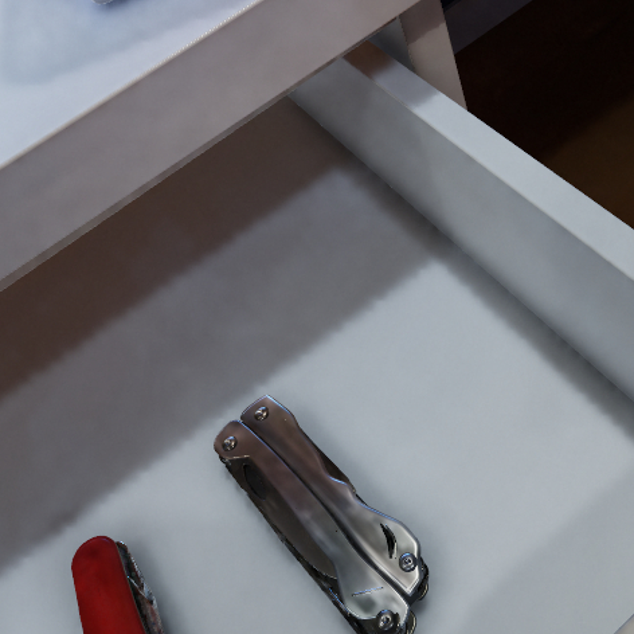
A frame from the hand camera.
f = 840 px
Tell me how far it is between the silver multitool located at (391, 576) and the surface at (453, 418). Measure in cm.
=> 6.6
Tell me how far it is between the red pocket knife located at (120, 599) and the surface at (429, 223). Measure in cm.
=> 18.9
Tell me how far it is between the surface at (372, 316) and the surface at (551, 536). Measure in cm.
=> 11.3
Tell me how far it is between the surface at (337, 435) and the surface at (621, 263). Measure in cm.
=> 12.9
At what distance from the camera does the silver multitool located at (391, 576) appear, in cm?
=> 26.1
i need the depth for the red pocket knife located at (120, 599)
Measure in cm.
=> 28.8
